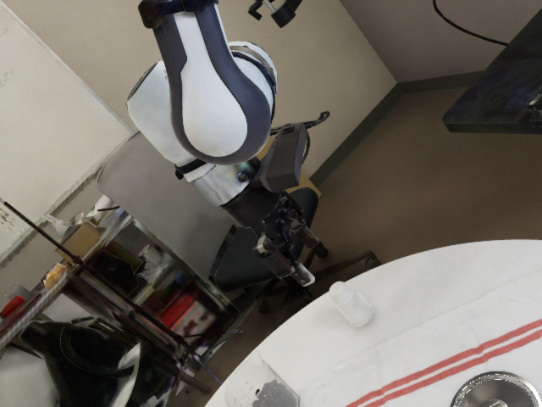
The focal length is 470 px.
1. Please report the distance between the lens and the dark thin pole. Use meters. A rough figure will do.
1.9 m.
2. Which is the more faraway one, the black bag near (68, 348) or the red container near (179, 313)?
The red container.
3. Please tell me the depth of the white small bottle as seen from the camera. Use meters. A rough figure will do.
0.7 m.
